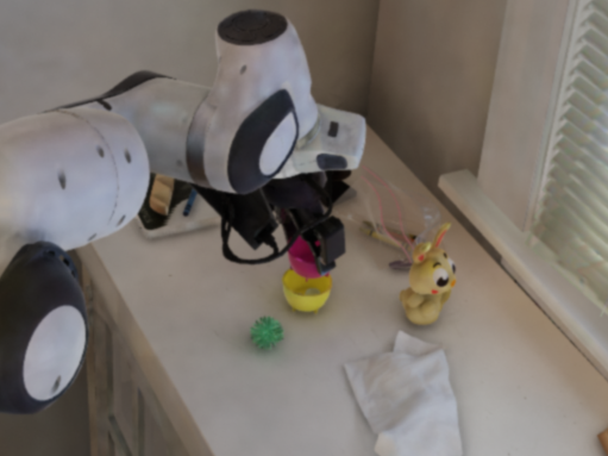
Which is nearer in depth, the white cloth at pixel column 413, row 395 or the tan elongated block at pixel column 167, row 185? Closer: the white cloth
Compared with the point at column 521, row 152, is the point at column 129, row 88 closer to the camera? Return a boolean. true
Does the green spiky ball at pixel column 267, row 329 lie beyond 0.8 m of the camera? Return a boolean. true
